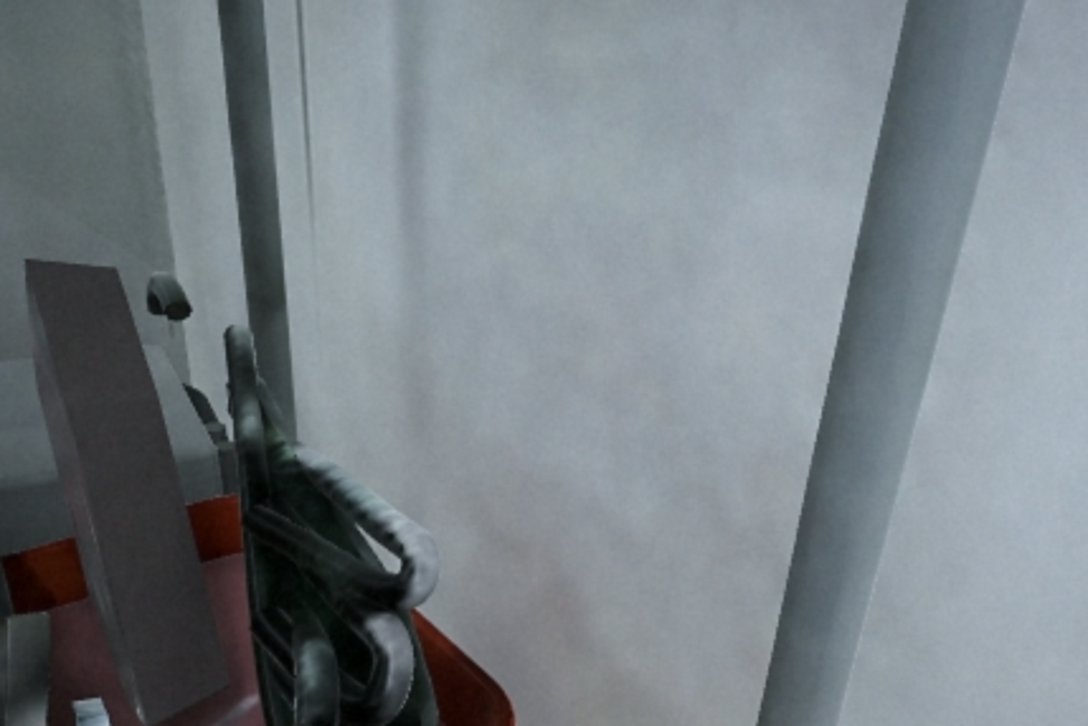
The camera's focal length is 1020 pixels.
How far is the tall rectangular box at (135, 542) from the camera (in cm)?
45.6
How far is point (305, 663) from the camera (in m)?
0.334
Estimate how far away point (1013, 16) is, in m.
0.217
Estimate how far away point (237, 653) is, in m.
0.535
